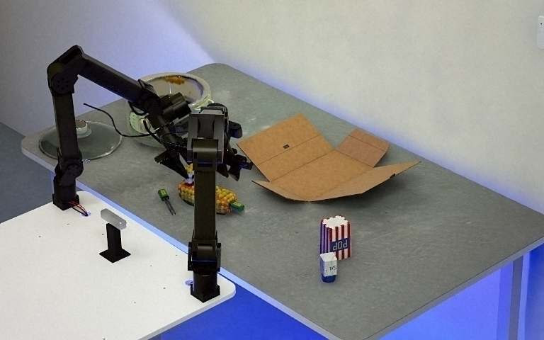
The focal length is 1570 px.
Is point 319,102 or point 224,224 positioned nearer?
point 224,224

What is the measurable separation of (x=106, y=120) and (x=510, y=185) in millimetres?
1257

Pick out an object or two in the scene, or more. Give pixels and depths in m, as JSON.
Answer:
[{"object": "striped container", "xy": [341, 233], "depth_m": 4.029}, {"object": "salt", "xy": [325, 260], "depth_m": 3.939}, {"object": "box", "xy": [307, 158], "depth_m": 4.520}]

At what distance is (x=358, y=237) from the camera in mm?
4160

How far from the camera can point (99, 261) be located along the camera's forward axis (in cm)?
408.5

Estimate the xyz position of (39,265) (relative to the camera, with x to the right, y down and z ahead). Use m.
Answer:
(-0.603, 0.247, 4.073)

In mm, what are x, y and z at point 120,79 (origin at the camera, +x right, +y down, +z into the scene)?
(-403, -241, 4185)

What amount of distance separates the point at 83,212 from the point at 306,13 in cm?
94.6

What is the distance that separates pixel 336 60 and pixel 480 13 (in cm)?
63.5

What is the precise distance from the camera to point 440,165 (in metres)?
4.497

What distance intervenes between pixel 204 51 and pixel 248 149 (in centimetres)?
78.9

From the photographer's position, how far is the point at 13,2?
5.992m

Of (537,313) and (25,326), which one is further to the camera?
(537,313)

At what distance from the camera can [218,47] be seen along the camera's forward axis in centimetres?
510.3

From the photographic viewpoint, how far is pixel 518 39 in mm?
4096

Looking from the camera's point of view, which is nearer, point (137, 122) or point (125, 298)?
point (125, 298)

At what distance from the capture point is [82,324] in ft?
12.586

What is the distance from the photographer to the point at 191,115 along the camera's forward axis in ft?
12.434
